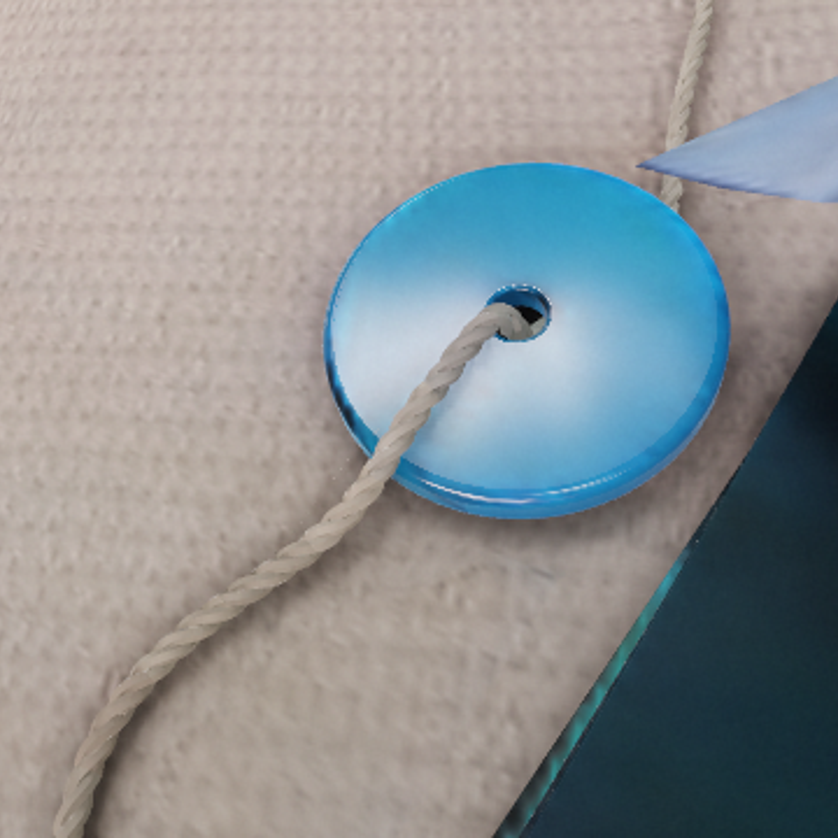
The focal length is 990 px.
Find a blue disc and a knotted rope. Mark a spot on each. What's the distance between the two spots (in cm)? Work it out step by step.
Blue disc: at (564, 431), depth ~ 23.9 cm
Knotted rope: at (401, 422), depth ~ 24.3 cm
Offset in the image plane ~ 3.9 cm
Depth offset = 24.3 - 23.9 = 0.4 cm
Total distance = sqrt(offset in the image plane**2 + depth offset**2) = sqrt(3.9**2 + 0.4**2) = 3.9 cm
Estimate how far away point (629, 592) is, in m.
0.233
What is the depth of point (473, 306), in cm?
25.9
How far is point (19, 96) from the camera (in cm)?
35.3
